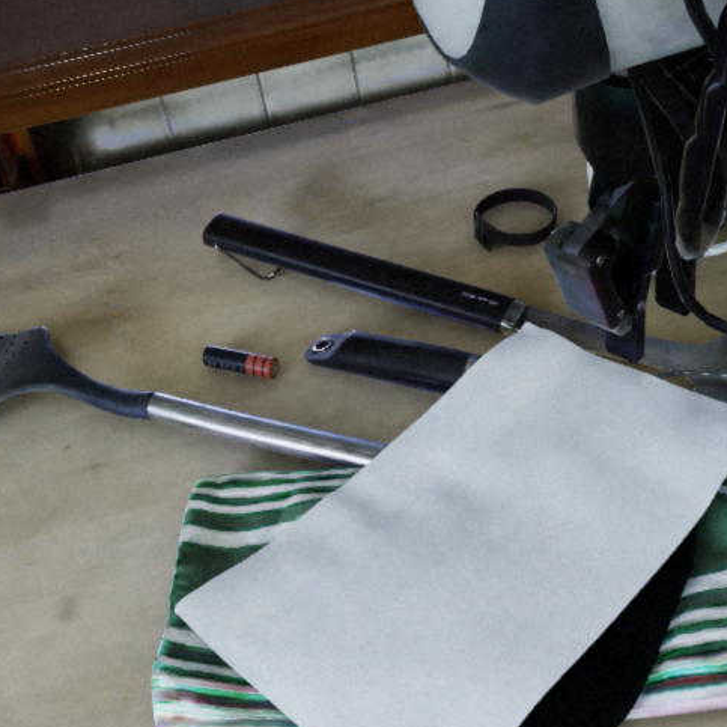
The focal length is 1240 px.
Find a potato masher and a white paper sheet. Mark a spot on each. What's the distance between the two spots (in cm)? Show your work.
Potato masher: pixel (440, 377), depth: about 74.3 cm
White paper sheet: pixel (562, 520), depth: about 64.5 cm
Offset in the image plane: about 9.8 cm
Depth offset = 74.3 - 64.5 = 9.8 cm
Straight-line distance = sqrt(offset in the image plane^2 + depth offset^2) = sqrt(9.8^2 + 9.8^2) = 13.9 cm
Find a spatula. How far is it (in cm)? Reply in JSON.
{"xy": [15, 360], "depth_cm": 79.2}
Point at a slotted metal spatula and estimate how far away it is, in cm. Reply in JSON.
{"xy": [358, 270], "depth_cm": 82.0}
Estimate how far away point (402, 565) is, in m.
0.633
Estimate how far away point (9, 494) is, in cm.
74.6
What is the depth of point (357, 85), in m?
1.070
